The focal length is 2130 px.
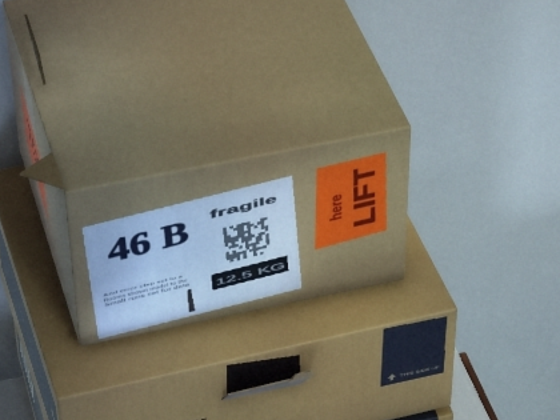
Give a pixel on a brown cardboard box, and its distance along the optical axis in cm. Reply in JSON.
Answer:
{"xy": [92, 394], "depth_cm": 156.8}

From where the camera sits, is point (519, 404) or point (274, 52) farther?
point (519, 404)

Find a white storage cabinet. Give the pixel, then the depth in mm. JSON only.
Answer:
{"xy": [488, 411], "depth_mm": 1841}

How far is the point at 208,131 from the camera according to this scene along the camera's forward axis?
1544 millimetres

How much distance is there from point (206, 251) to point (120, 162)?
10.1 centimetres

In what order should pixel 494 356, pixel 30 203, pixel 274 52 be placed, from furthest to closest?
pixel 494 356 > pixel 30 203 > pixel 274 52

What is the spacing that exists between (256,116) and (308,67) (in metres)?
0.070

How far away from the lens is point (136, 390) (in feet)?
5.181

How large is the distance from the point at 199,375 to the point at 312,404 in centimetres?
10.8

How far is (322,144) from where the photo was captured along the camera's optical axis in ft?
5.035

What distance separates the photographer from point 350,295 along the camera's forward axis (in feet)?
5.379

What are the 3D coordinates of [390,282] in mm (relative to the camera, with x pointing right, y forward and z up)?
(85, 1647, -56)

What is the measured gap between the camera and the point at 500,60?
186.0 cm

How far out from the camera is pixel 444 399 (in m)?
1.693

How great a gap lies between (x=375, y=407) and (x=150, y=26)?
0.345 meters

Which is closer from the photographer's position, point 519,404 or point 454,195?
point 454,195

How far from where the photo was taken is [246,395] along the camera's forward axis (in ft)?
5.312

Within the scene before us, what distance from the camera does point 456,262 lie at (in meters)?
1.987

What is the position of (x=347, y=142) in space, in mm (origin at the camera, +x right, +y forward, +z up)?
(49, 1540, 49)
